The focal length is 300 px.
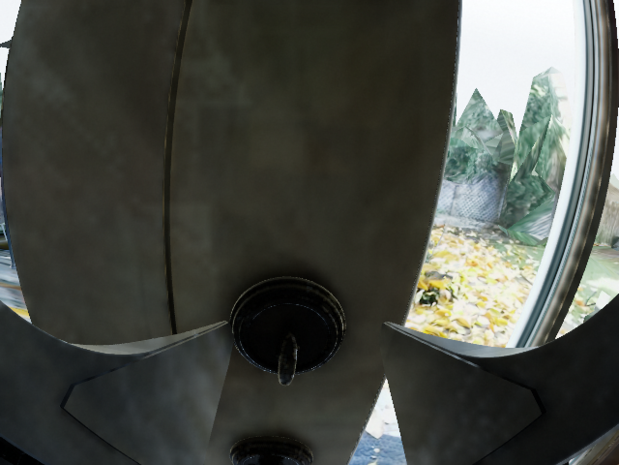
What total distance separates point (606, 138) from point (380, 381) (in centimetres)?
23.7

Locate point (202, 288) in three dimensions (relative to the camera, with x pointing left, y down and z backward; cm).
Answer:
(5.6, 2.9, -15.1)

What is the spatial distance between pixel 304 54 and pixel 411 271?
0.120 meters

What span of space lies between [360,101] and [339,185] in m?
0.040

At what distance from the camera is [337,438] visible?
197 mm

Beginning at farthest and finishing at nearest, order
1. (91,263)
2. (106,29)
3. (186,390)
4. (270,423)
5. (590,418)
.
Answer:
(270,423)
(91,263)
(106,29)
(186,390)
(590,418)

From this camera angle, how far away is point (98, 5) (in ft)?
0.326

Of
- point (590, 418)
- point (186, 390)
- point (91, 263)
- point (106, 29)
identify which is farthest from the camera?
point (91, 263)

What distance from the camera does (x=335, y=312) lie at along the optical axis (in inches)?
5.87

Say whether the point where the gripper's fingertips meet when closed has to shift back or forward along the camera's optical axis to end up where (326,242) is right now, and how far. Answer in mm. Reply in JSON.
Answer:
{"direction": "forward", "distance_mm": 24}

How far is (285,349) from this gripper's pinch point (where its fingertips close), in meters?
0.022

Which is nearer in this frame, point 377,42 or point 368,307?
point 377,42

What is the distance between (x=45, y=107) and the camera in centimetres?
11.4

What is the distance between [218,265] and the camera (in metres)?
0.148

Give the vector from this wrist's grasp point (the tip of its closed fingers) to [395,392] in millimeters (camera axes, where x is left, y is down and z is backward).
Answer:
(-33, 17, 25)

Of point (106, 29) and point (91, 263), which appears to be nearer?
point (106, 29)

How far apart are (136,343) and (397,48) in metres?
0.151

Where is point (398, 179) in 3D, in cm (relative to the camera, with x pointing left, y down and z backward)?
(-4.3, -2.5, -13.8)

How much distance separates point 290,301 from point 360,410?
0.112 metres

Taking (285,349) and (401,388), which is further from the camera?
(285,349)

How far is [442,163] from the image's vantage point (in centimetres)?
13.9

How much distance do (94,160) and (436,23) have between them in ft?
0.607

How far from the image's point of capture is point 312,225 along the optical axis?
0.143 meters

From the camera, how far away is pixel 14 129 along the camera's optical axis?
115 mm

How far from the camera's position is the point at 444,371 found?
0.204ft

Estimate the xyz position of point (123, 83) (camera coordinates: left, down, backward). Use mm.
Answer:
(90, -72, -116)

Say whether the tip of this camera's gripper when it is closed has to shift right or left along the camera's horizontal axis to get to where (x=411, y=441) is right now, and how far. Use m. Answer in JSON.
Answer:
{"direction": "right", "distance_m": 0.034}
